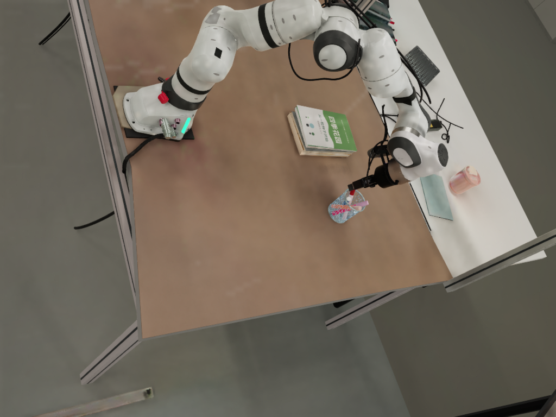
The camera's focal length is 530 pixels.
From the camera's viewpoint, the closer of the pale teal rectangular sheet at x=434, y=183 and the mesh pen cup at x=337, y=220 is the mesh pen cup.
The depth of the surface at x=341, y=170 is 2.02m.
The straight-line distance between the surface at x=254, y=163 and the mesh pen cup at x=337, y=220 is 0.36m.
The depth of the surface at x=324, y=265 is 1.75m.
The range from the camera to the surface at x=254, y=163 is 1.80m.
